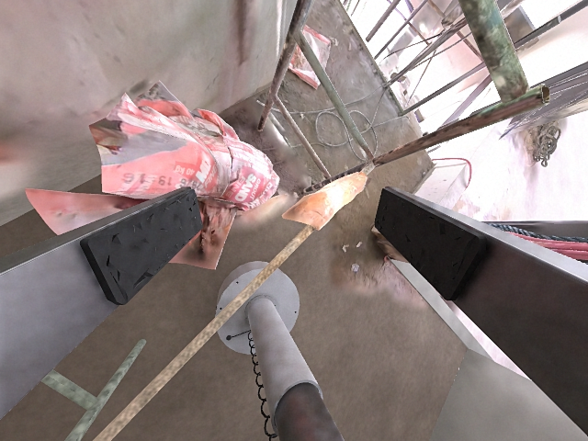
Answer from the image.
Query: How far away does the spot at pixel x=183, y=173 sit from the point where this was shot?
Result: 551 mm
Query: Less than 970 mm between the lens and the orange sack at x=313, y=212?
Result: Yep
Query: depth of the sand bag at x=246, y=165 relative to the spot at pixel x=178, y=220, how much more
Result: 786 mm
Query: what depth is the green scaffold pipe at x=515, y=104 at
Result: 386 mm
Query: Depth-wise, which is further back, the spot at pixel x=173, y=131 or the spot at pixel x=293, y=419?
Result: The spot at pixel x=173, y=131
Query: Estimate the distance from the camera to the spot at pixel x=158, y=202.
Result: 67 mm
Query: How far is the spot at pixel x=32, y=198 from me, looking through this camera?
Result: 548 mm
